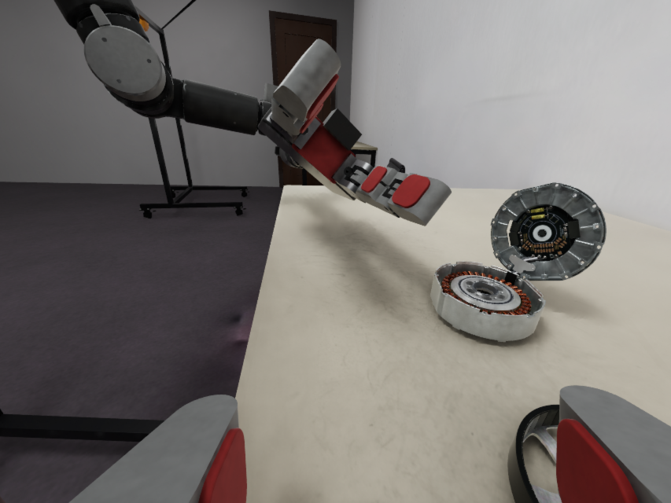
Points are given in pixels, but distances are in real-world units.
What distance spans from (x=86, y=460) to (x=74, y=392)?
327mm

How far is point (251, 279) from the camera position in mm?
1879

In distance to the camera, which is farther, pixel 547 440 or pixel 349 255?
pixel 349 255

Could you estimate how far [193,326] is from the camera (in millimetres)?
1453

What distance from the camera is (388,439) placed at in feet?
0.496

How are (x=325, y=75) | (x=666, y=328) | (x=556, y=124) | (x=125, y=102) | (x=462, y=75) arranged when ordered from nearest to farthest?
(x=325, y=75) < (x=666, y=328) < (x=125, y=102) < (x=556, y=124) < (x=462, y=75)

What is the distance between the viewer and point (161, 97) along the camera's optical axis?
421 mm

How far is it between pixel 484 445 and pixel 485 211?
1.805ft

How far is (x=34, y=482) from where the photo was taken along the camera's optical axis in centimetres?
85.5

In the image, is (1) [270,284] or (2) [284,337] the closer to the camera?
(2) [284,337]

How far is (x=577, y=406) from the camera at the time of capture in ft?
0.255

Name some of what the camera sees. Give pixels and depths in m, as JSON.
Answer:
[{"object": "motor housing", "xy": [517, 306], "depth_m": 0.224}]

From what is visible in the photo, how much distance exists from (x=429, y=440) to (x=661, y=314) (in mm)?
302

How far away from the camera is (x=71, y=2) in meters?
0.359

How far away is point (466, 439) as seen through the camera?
149mm

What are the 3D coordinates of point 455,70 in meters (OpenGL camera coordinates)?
(0.595, 0.879, -1.290)

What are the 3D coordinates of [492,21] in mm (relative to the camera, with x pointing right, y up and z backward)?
(622, 897, -1022)

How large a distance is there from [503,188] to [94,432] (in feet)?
4.931
